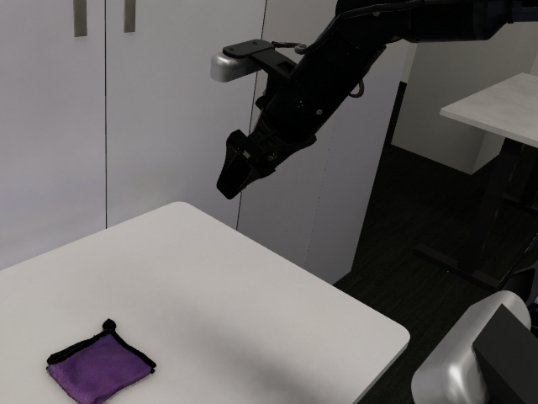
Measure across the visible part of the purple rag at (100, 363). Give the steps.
Real span ≈ 10.8 cm
Edges: (62, 389), (130, 345)
Span in the image = √((130 − 62)² + (389 − 345)²) = 81 px
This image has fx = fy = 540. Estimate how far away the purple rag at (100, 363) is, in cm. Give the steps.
Distance from the camera = focal length × real span / span in the image = 540 × 10.8 / 81 = 72.0 cm
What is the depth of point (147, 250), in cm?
104.6
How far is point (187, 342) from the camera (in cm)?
84.6
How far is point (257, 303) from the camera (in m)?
0.953
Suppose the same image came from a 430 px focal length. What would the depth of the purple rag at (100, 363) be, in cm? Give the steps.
Distance from the camera = focal length × real span / span in the image = 430 × 10.8 / 81 = 57.3 cm
